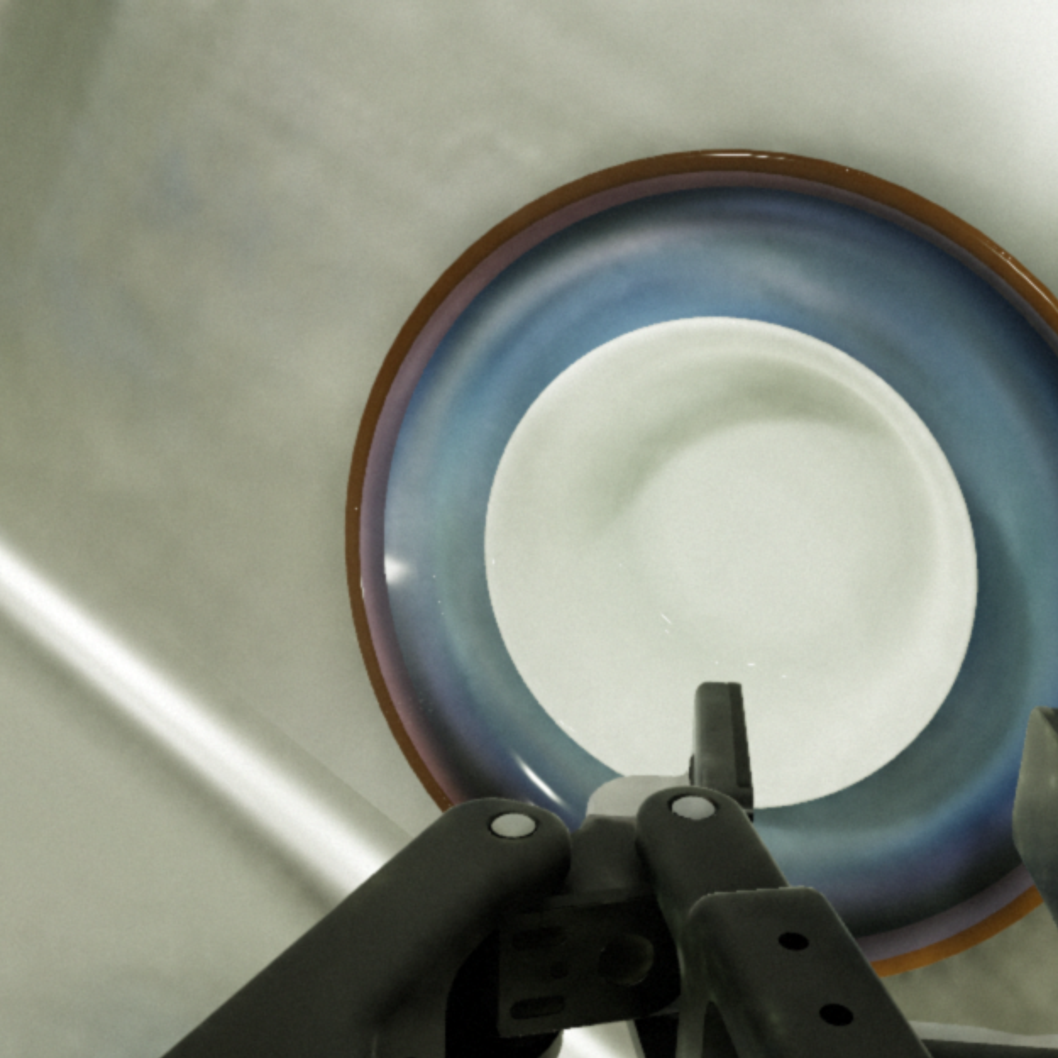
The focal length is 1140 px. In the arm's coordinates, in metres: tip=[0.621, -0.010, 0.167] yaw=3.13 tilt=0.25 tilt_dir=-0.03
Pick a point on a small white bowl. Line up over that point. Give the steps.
Small white bowl: pixel (859, 613)
Spot straight below the gripper: (928, 552)
Offset right in the picture ≈ -0.016 m
Offset up in the picture ≈ -0.021 m
Picture right, in the arm's axes = (cos(yaw), sin(yaw)) = (cos(3.13), sin(3.13)) = (-1.000, 0.012)
Picture up, in the arm's axes = (-sin(yaw), cos(yaw)) = (-0.012, -1.000)
Move = offset right * picture right + offset up * picture up = -0.016 * (-1.000, 0.012) + (-0.021) * (-0.012, -1.000) = (0.016, 0.021) m
New position = tip + move = (0.621, -0.010) + (0.016, 0.021) = (0.637, 0.011) m
Length of the move = sqrt(0.016^2 + 0.021^2) = 0.026 m
Lined up before moving (within 0.02 m)? 0.026 >= 0.02, so no
